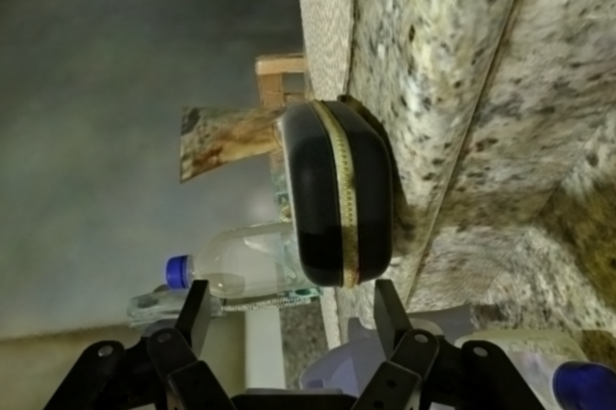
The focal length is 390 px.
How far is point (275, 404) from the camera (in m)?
0.112
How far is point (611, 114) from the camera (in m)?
0.207
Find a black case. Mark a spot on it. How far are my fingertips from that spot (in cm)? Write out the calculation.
Where the fingertips would meet: at (293, 286), depth ≈ 19.3 cm
Black case: at (317, 147), depth ≈ 21.2 cm
Forward = object depth − fingertip depth = 21.2 − 19.3 = 1.9 cm
Right of the fingertips ≈ 1.3 cm
Down from the fingertips ≈ -7.0 cm
Distance = √(forward² + right² + down²) = √(1.9² + 1.3² + (-7.0)²) = 7.4 cm
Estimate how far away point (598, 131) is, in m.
0.217
